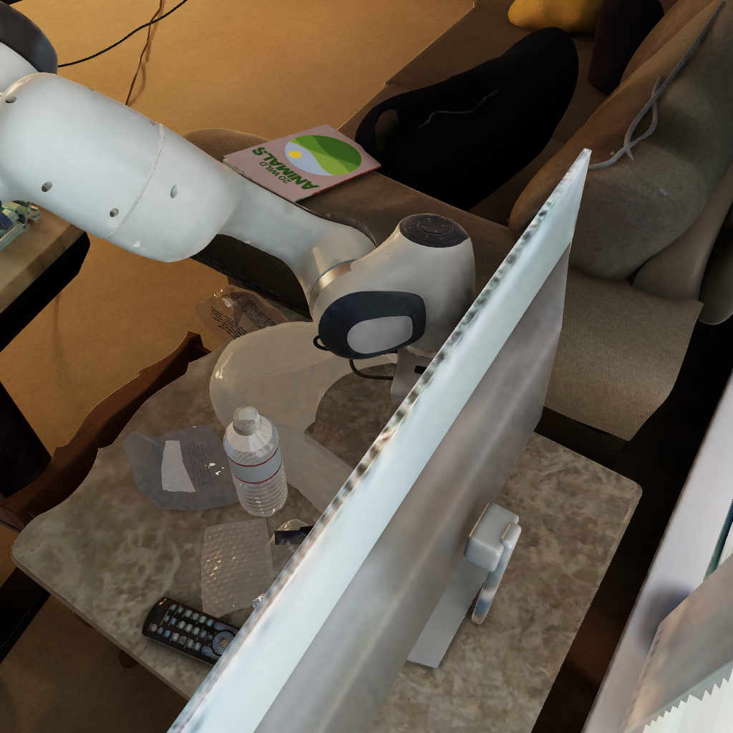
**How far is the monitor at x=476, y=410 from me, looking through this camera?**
632 millimeters

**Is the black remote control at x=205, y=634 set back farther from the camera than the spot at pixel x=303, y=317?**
nope

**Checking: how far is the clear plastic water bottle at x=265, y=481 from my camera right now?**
852 millimeters

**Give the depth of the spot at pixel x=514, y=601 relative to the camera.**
862 millimeters

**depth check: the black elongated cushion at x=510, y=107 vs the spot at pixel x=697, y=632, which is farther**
the black elongated cushion at x=510, y=107

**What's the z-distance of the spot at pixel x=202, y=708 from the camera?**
374 millimeters

